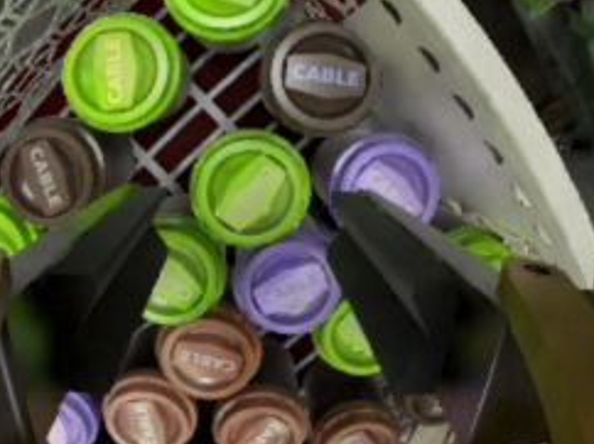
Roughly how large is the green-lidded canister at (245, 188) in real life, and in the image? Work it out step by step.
True size: about 5.0 cm
Edge pixels: (196, 213), (304, 160)
Size in the image = sqrt((304 - 196)^2 + (213 - 160)^2) = 120 px
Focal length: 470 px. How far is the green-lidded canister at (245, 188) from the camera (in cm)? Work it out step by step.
Distance = focal length * true size / size in the image = 470 * 5.0 / 120 = 19.6 cm
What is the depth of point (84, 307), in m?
0.06
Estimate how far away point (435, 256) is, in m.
0.07
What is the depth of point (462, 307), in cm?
6.4
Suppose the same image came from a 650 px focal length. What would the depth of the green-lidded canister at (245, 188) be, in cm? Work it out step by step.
Distance = focal length * true size / size in the image = 650 * 5.0 / 120 = 27.1 cm
